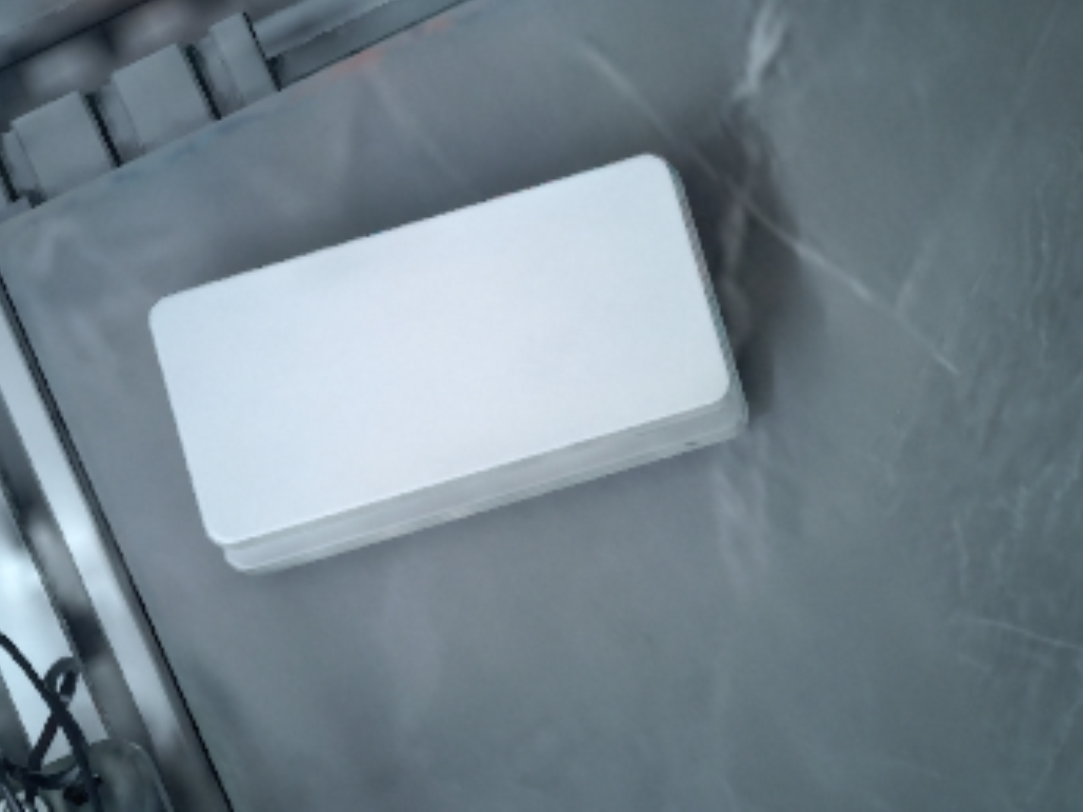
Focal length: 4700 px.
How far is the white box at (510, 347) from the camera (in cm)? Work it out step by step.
Actual span ≈ 14.0 cm
Edges: (183, 443), (713, 288)
Span in the image = √((713 − 183)² + (443 − 288)²) = 552 px
Distance = focal length × actual span ÷ span in the image = 4700 × 14.0 ÷ 552 = 119.2 cm
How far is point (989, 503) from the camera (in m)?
1.225
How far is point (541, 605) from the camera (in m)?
1.237
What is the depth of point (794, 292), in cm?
123.8
